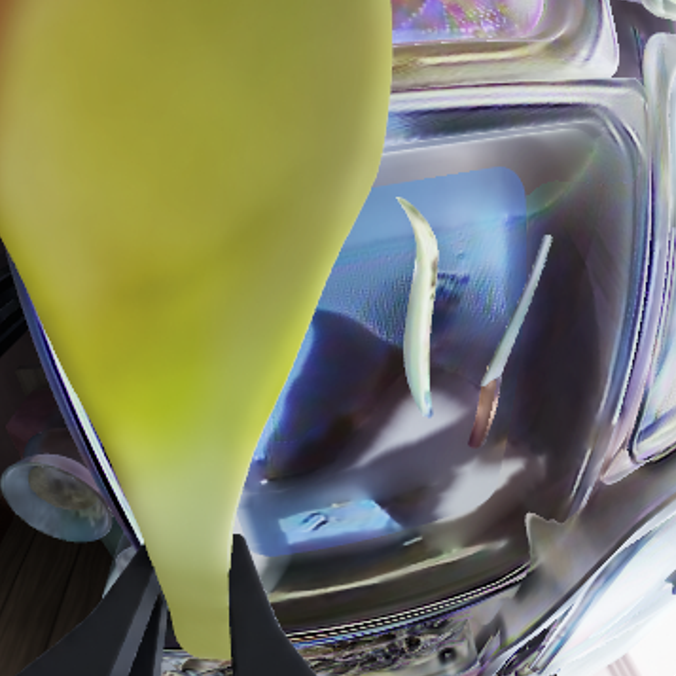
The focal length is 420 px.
### Report the depth value at the thin curved strip located at x=419, y=286. [centimeters] Round it.
Approx. 21 centimetres

### The surface at x=214, y=444: more than 4 centimetres from the lens or not?
Yes

### Going by depth from the camera, is the yellow-green spoon located at x=112, y=129 the nearer one relative to the rectangular food tray located at x=665, y=59?
Yes

### quick check: the surface at x=642, y=377 or the surface at x=351, y=587 closer to cam?
The surface at x=642, y=377

### Quick one: depth of the surface at x=364, y=474, in centimeters? Round it.
Approx. 26 centimetres

